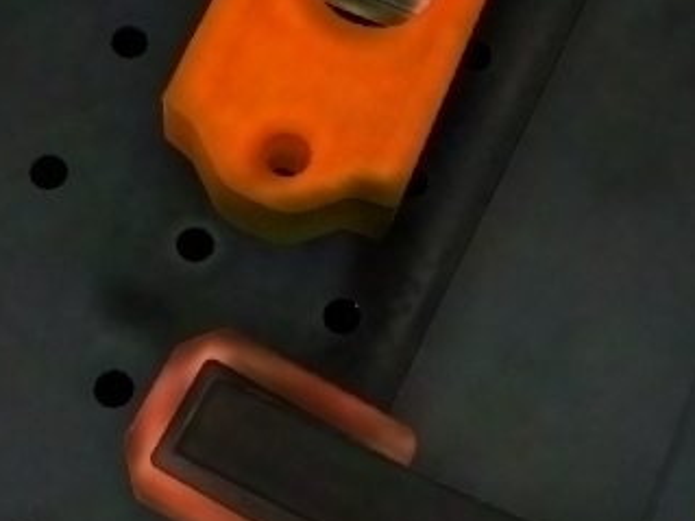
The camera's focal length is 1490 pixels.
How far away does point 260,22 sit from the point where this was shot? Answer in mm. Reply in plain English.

It's about 227 millimeters away.

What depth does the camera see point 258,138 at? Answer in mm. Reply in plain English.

The camera is 222 millimeters from point 258,138.

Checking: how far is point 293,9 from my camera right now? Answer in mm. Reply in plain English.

Estimated at 228 millimeters.

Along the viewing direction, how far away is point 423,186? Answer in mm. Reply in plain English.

About 242 millimeters.

